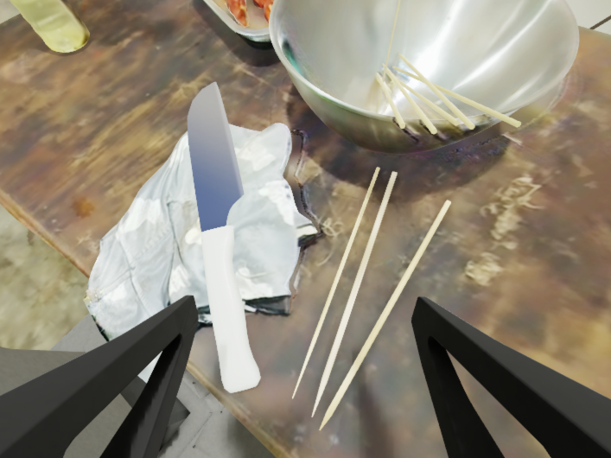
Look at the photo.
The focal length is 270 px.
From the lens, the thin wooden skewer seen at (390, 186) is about 26.7 cm away.
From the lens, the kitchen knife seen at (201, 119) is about 24.8 cm away.
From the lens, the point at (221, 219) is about 22.5 cm away.
